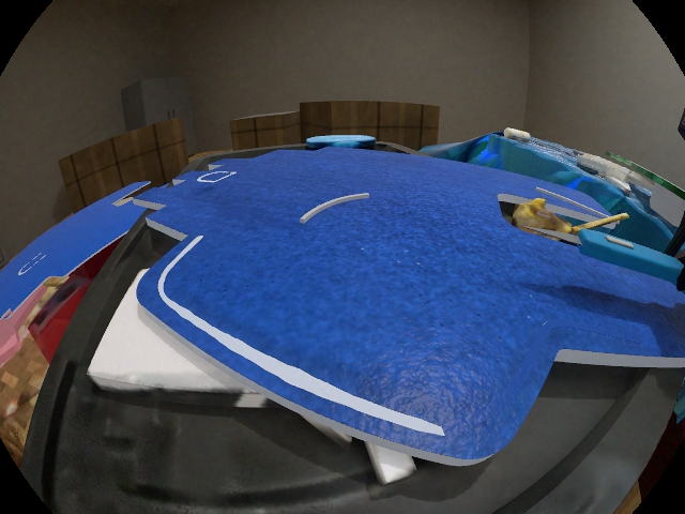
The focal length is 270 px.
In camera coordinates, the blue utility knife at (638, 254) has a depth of 9.9 centimetres.
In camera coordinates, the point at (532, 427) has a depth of 9.3 centimetres.
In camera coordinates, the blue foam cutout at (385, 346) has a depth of 11.4 centimetres.
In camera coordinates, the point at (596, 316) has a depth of 11.4 centimetres.
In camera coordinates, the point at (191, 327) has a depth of 12.1 centimetres.
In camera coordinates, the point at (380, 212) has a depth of 23.4 centimetres.
